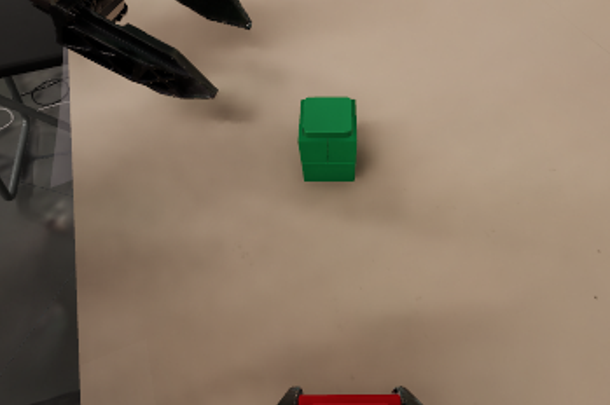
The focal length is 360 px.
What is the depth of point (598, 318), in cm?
18.1
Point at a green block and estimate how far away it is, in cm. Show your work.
Pixel: (334, 161)
Edge pixels: (326, 96), (326, 181)
Size in the image = 181 - 96 = 85 px
Actual size ≈ 5.1 cm
Depth = focal length × actual size / size in the image = 360 × 5.1 / 85 = 21.6 cm
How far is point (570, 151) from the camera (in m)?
0.24
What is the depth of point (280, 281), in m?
0.19
